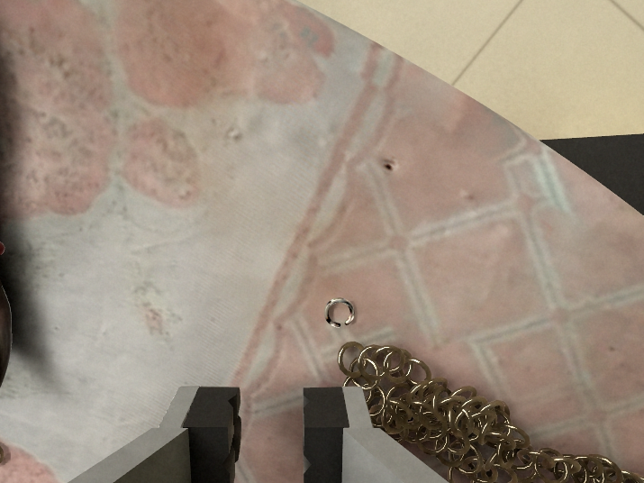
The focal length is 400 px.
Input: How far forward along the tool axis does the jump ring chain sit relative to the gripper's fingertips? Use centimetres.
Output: ~1.1 cm
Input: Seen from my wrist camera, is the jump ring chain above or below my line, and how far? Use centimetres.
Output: down 0.8 cm
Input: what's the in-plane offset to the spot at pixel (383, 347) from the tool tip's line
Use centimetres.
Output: right 3.1 cm, up 1.0 cm
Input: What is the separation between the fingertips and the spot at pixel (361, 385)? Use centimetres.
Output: ~2.9 cm
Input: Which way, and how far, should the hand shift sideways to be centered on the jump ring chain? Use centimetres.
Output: right 5.5 cm
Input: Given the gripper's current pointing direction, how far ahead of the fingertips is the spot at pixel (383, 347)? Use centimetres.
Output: ~1.3 cm
